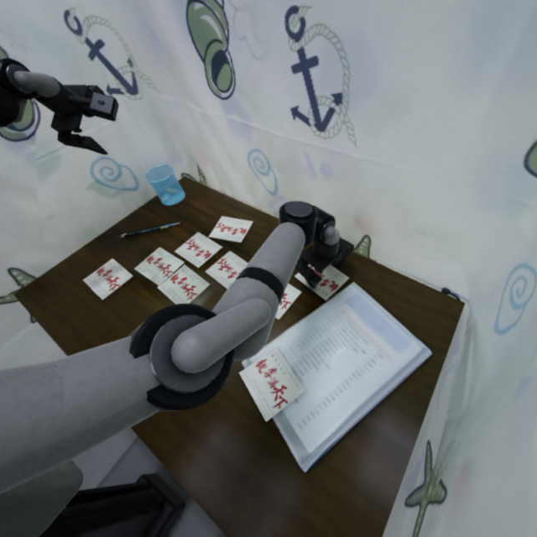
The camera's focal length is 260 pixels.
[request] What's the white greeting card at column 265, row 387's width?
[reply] Somewhere near 9.0 cm.
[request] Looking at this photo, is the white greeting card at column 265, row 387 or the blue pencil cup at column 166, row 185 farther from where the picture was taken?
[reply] Farther: the blue pencil cup
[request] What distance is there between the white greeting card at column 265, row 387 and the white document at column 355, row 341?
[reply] Around 20.7 cm, point to point.
